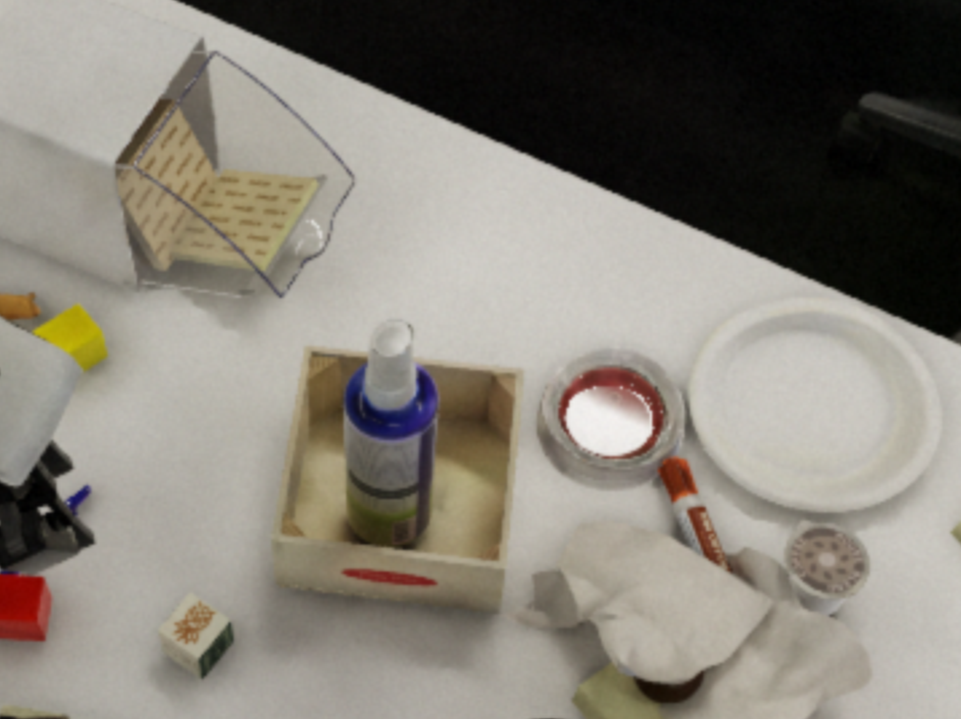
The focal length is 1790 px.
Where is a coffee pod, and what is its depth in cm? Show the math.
Position in the image: (828, 575)
Edge pixels: (786, 540), (858, 592)
Span in pixels = sqrt((858 - 786)**2 + (592 - 540)**2) = 89 px
Physical span ~ 4.8 cm
Distance from the camera = focal length * physical span / span in pixels = 1790 * 4.8 / 89 = 96.5 cm
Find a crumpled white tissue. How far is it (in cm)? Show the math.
Position in the image: (653, 604)
Edge pixels: (572, 538), (810, 714)
Span in pixels = sqrt((810 - 572)**2 + (714 - 538)**2) = 296 px
Physical span ~ 16.6 cm
Distance from the camera = focal length * physical span / span in pixels = 1790 * 16.6 / 296 = 100.4 cm
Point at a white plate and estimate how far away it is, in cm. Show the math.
Position in the image: (828, 393)
Edge pixels: (690, 405), (938, 405)
Span in pixels = 938 - 690 = 248 px
Physical span ~ 14.9 cm
Distance from the camera = focal length * physical span / span in pixels = 1790 * 14.9 / 248 = 107.5 cm
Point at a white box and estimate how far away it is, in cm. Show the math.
Position in the image: (30, 89)
Edge pixels: (94, 273), (194, 32)
Span in pixels = sqrt((194 - 94)**2 + (273 - 32)**2) = 261 px
Physical span ~ 17.4 cm
Distance from the camera = focal length * physical span / span in pixels = 1790 * 17.4 / 261 = 119.3 cm
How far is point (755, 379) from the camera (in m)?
1.118
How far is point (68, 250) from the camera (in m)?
1.173
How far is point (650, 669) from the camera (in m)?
0.977
